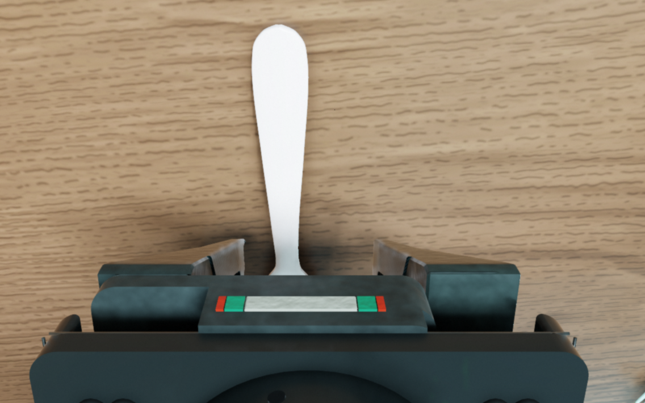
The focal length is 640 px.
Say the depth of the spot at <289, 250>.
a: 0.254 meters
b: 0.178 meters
a: 0.254 meters
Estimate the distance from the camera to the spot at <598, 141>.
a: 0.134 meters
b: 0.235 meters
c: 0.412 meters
b: 0.235 meters
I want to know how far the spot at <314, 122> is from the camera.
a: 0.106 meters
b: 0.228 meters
b: 0.228 meters
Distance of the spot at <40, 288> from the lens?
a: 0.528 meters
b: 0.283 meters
b: 0.283 meters
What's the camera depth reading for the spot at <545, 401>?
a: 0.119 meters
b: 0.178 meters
a: 0.119 meters
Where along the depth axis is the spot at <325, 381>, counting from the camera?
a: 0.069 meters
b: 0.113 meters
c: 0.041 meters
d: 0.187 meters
b: 0.113 meters
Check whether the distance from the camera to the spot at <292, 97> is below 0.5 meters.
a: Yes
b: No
a: Yes
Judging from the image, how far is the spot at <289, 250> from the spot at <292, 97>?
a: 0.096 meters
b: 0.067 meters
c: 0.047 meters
b: 0.067 meters
